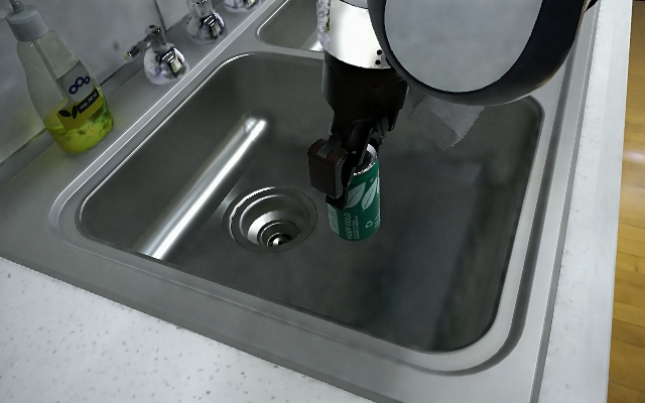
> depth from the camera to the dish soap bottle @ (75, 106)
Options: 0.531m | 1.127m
0.531m
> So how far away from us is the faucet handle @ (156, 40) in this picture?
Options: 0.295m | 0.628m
0.628m
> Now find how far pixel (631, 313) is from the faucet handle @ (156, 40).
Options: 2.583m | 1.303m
1.303m
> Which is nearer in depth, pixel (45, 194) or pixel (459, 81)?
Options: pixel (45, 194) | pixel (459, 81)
pixel (459, 81)
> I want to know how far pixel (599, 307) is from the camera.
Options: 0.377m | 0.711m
0.377m
